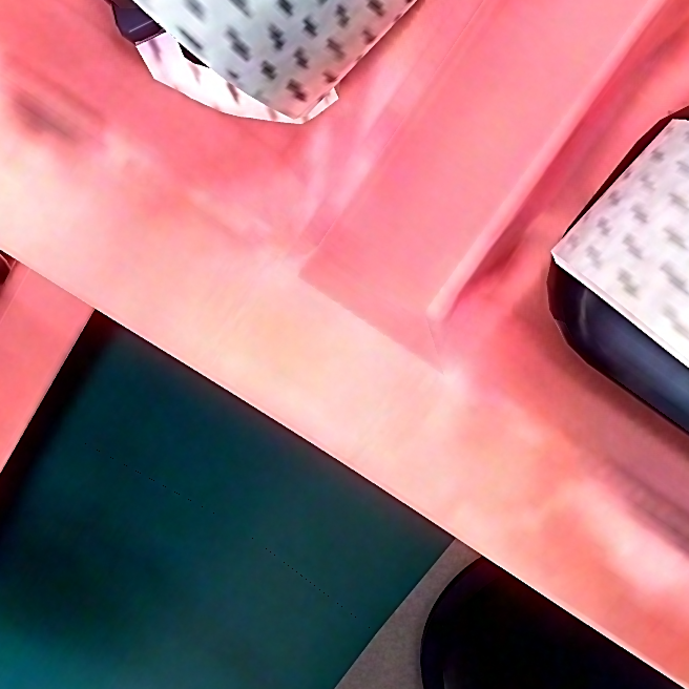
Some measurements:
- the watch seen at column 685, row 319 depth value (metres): 0.138
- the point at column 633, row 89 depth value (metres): 0.176
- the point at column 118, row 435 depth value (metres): 0.356
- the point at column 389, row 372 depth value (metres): 0.171
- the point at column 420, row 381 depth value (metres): 0.172
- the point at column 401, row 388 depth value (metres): 0.172
